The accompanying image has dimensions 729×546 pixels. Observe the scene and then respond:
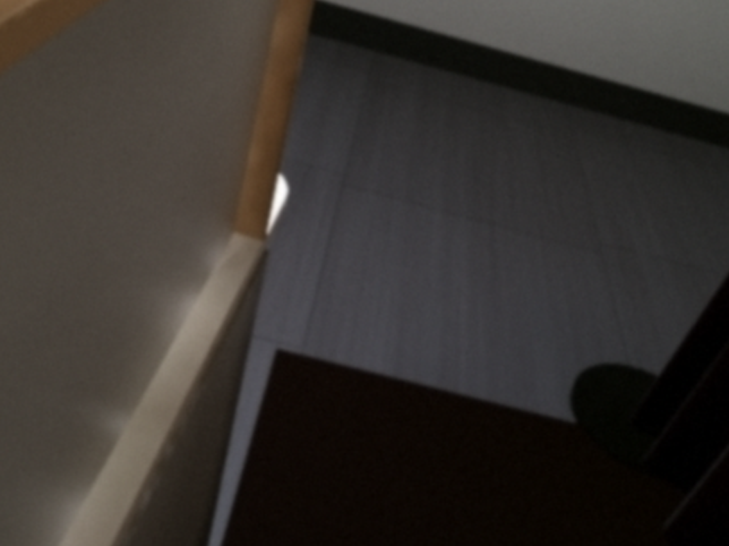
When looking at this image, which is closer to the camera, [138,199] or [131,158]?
[131,158]

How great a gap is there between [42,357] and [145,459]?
15.1 cm

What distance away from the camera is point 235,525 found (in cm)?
102.0

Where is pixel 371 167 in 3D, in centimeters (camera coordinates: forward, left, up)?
(186.6, -1.6, 24.3)

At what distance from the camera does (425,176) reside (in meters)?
1.894

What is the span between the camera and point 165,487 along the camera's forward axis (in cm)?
43.6

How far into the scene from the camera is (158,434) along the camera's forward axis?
0.414 metres

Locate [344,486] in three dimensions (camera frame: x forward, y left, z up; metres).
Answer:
(1.112, 0.028, -0.299)

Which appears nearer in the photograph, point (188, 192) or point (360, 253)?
point (188, 192)

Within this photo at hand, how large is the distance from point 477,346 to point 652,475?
361 millimetres

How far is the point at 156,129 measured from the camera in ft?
1.028

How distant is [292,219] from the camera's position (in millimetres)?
1619

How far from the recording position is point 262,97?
50.9 centimetres

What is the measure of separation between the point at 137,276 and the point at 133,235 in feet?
0.096

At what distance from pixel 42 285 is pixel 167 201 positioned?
121 millimetres

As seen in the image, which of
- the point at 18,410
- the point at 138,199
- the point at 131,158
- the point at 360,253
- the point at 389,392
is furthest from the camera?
the point at 360,253

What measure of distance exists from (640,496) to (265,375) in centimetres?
61.1

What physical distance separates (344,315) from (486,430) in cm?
32.4

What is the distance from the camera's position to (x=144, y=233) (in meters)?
0.339

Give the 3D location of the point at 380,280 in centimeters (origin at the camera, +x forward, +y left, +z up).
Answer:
(152.7, -3.0, -1.4)

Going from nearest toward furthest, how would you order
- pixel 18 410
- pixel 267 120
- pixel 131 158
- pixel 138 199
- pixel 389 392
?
pixel 18 410
pixel 131 158
pixel 138 199
pixel 267 120
pixel 389 392

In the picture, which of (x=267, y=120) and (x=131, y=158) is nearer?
(x=131, y=158)

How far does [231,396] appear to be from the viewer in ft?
2.046
